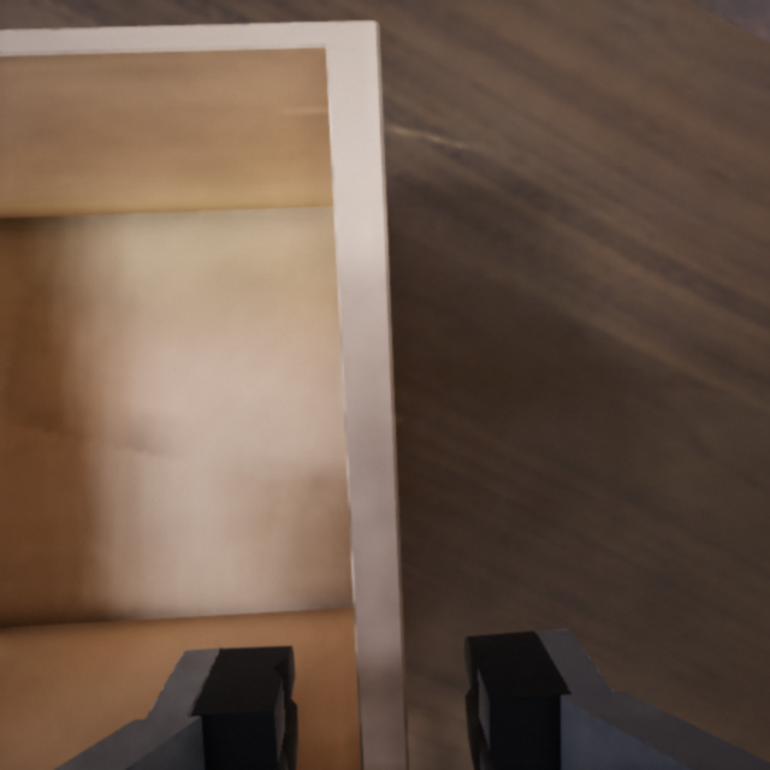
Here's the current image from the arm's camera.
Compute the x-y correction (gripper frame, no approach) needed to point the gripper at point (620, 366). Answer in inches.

right by 2.5in, up by 1.6in

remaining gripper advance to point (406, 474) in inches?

2.8in

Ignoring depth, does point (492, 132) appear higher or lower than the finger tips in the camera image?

higher

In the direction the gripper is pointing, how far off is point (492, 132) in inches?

2.7in

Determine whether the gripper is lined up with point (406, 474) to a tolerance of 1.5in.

yes

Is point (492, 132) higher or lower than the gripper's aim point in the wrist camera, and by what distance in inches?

up by 3.9in

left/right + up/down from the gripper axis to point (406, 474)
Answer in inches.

right by 0.3in, up by 0.5in

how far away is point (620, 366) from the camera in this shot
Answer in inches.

6.1in

